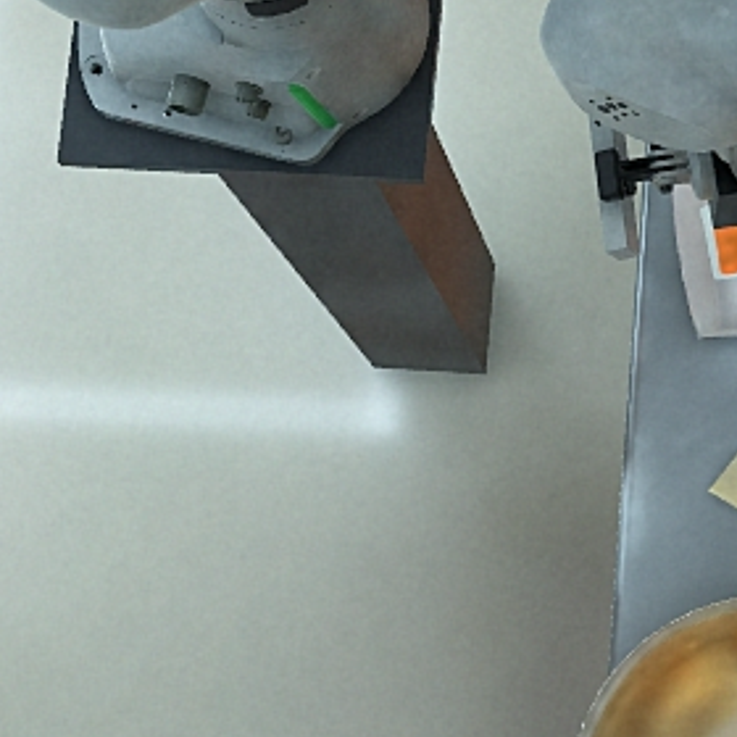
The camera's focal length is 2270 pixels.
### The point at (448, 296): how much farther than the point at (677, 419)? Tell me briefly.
Close to 0.60 m.

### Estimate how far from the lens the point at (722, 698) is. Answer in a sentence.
I'd say 1.33 m.

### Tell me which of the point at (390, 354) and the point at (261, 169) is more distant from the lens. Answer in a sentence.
That would be the point at (390, 354).

